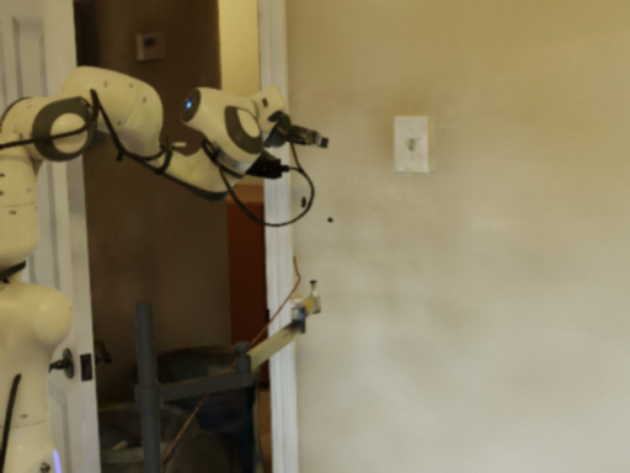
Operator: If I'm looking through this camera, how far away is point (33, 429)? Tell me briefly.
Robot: 2.43m, roughly.
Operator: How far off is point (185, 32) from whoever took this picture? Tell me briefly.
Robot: 4.61m, roughly.
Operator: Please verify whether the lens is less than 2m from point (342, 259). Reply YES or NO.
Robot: NO
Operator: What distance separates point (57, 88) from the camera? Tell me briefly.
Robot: 2.78m.
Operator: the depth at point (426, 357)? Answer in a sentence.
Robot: Its depth is about 3.10m.
